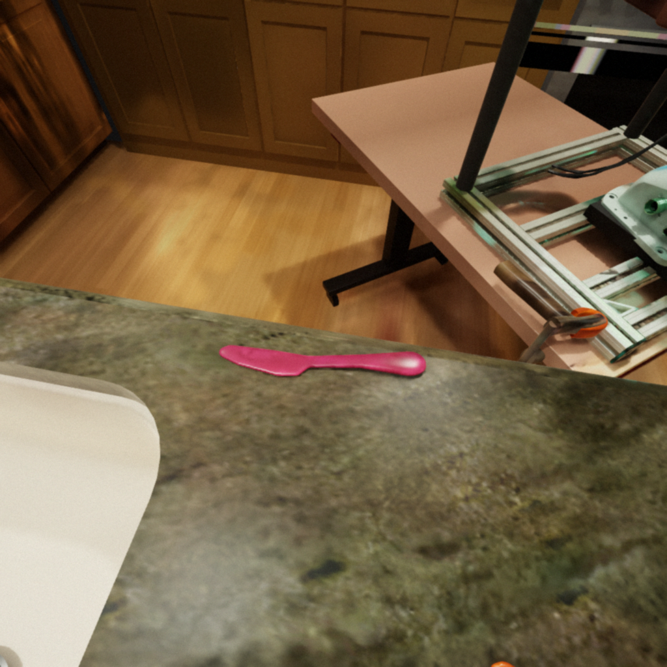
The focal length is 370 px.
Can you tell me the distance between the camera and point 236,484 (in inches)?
9.97

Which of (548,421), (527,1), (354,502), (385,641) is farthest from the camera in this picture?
(527,1)

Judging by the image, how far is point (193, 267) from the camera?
1.596 metres

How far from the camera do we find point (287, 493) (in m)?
0.251

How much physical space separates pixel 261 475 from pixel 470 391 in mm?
172

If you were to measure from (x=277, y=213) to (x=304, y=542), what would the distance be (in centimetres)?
174.1

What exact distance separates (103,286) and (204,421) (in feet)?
5.031

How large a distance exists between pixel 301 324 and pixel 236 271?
15.81 inches

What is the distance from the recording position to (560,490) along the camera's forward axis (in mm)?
256

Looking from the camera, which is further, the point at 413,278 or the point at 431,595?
the point at 413,278

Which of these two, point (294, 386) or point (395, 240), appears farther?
point (395, 240)

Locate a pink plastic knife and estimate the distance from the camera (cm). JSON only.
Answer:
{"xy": [247, 357], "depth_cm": 30.5}

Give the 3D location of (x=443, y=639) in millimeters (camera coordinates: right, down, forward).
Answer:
(62, 173, 210)

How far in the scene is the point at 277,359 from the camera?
30.5 cm

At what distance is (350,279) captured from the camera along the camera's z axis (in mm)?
1426

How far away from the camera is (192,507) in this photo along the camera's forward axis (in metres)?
0.245

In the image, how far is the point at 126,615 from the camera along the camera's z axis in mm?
213

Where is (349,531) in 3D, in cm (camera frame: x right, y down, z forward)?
(1.0, 12.8, 23.9)
